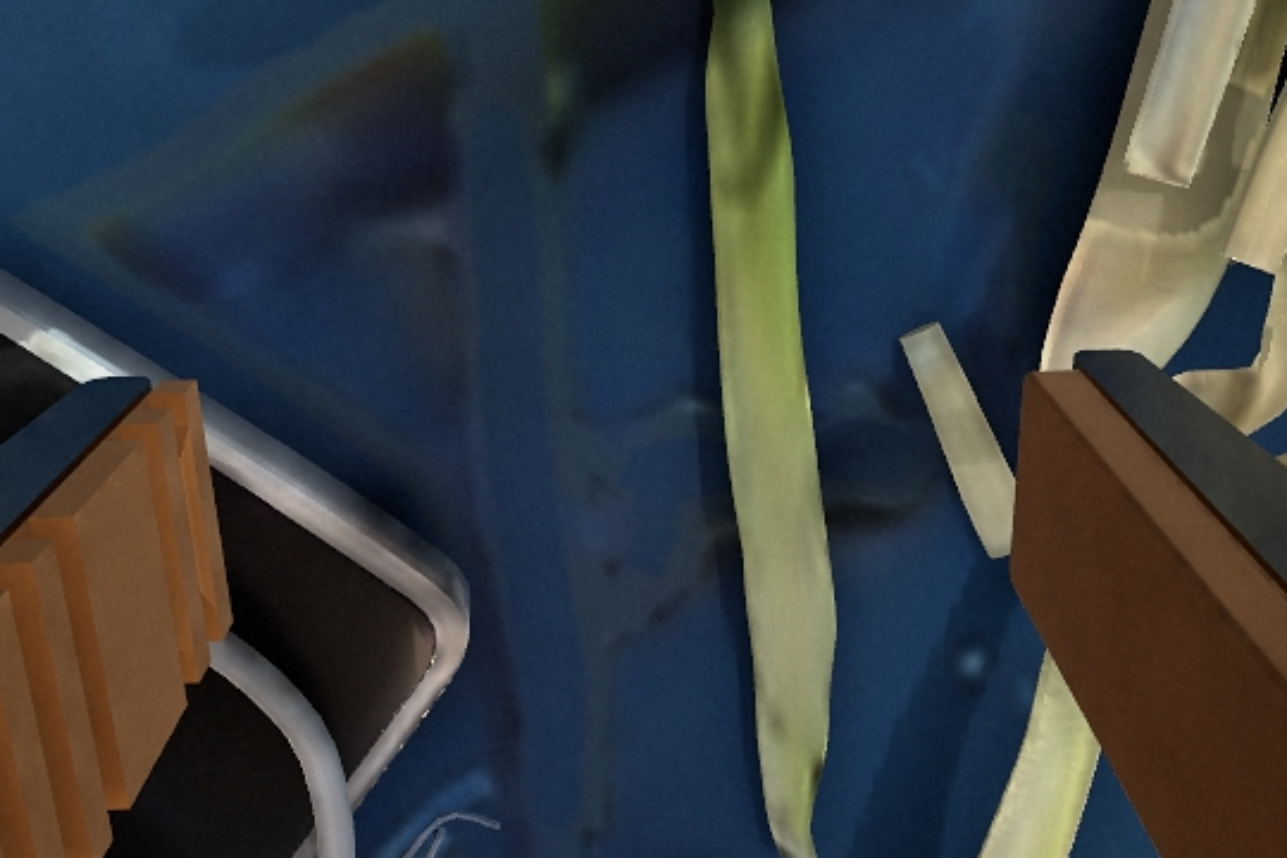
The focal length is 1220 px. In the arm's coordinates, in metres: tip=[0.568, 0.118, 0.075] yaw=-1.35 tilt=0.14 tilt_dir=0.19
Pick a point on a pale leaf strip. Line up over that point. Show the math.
Pale leaf strip: at (928, 349)
Where the gripper would land: (626, 282)
Offset right in the image: about 0.036 m
Offset up in the image: about -0.009 m
Image right, in the arm's axes = (cos(yaw), sin(yaw)) = (cos(-1.35), sin(-1.35)) = (0.219, -0.976)
Image up, in the arm's axes = (-sin(yaw), cos(yaw)) = (0.976, 0.219)
Move = offset right * image right + offset up * image up = 0.036 * (0.219, -0.976) + (-0.009) * (0.976, 0.219) = (-0.001, -0.037) m
Goal = tip + move = (0.568, 0.118) + (-0.001, -0.037) = (0.567, 0.081) m
Length of the move = sqrt((-0.001)^2 + (-0.037)^2) = 0.037 m
Already lined up (within 0.02 m)? 0.037 >= 0.02, so no
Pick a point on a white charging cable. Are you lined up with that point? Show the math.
White charging cable: at (303, 728)
Where the gripper would land: (626, 282)
Offset right in the image: about -0.037 m
Offset up in the image: about -0.048 m
Image right, in the arm's axes = (cos(yaw), sin(yaw)) = (cos(-1.35), sin(-1.35)) = (0.219, -0.976)
Image up, in the arm's axes = (-sin(yaw), cos(yaw)) = (0.976, 0.219)
Move = offset right * image right + offset up * image up = -0.037 * (0.219, -0.976) + (-0.048) * (0.976, 0.219) = (-0.055, 0.026) m
Goal = tip + move = (0.568, 0.118) + (-0.055, 0.026) = (0.513, 0.144) m
Length of the move = sqrt((-0.055)^2 + 0.026^2) = 0.061 m
Lined up (within 0.02 m)? 0.061 >= 0.02, so no
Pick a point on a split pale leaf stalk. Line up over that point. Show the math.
Split pale leaf stalk: at (1183, 234)
Where the gripper would land: (626, 282)
Offset right in the image: about 0.062 m
Offset up in the image: about 0.005 m
Image right, in the arm's axes = (cos(yaw), sin(yaw)) = (cos(-1.35), sin(-1.35)) = (0.219, -0.976)
Image up, in the arm's axes = (-sin(yaw), cos(yaw)) = (0.976, 0.219)
Move = offset right * image right + offset up * image up = 0.062 * (0.219, -0.976) + 0.005 * (0.976, 0.219) = (0.018, -0.059) m
Goal = tip + move = (0.568, 0.118) + (0.018, -0.059) = (0.586, 0.059) m
Length of the move = sqrt(0.018^2 + (-0.059)^2) = 0.062 m
Already lined up (within 0.02 m)? 0.062 >= 0.02, so no
